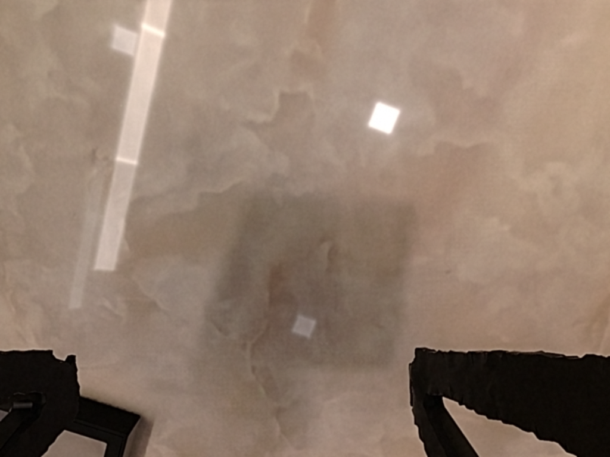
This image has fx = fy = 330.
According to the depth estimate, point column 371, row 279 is 12.8 centimetres from the camera.
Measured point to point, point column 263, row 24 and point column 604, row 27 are 10.7 centimetres apart.
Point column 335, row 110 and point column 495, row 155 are 5.7 centimetres apart.
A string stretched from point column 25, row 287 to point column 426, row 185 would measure 16.4 centimetres.
